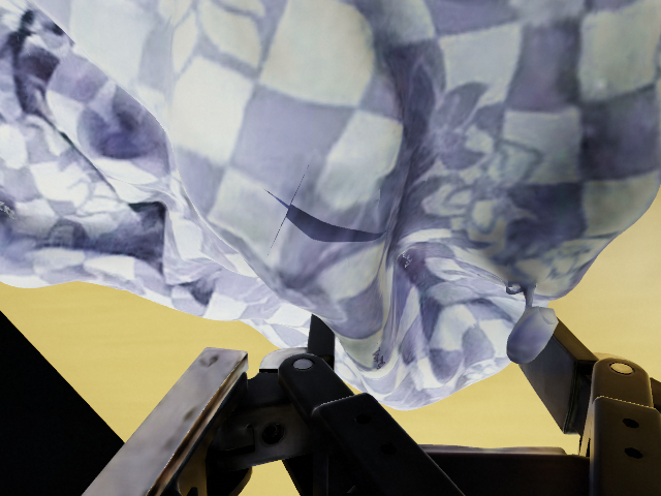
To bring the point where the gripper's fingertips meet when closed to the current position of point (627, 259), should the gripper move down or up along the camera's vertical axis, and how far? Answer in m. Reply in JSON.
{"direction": "up", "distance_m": 0.022}

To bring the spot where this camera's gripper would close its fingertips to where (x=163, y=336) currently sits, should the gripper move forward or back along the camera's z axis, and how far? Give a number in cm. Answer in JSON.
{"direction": "forward", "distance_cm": 13.1}

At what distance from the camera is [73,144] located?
15.2 centimetres

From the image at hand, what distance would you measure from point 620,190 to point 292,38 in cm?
6.5

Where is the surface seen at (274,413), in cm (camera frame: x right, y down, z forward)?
(-1.3, 3.8, 11.5)

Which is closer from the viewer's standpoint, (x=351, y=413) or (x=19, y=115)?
(x=351, y=413)

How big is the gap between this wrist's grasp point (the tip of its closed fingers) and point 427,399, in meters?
0.026

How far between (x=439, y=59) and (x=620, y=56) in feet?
0.103

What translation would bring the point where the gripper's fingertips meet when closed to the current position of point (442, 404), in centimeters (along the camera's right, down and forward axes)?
(2.6, 5.6, 9.4)

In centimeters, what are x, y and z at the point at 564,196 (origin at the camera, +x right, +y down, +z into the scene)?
(4.6, -1.0, 10.0)

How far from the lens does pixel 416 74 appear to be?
92mm

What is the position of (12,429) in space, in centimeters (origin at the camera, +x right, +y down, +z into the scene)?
(-103.4, 59.1, 167.6)

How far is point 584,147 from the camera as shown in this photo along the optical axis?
9.2 cm

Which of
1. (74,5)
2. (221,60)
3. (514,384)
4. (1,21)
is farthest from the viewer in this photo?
(514,384)

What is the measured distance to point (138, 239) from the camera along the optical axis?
0.180 meters

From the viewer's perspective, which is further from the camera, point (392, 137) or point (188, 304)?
point (188, 304)

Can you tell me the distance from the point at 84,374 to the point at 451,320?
296 millimetres

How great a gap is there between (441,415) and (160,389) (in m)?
0.187

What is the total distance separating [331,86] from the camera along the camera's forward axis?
80 millimetres

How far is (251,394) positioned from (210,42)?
0.251ft

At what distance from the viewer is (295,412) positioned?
11.7 centimetres

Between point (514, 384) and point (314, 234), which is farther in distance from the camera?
point (514, 384)

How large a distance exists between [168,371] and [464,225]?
0.259 meters

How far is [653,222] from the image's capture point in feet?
0.560

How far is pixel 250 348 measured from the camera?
0.284m

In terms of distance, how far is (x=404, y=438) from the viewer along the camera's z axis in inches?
3.44

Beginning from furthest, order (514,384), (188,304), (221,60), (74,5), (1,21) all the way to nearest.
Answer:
(514,384), (188,304), (1,21), (74,5), (221,60)
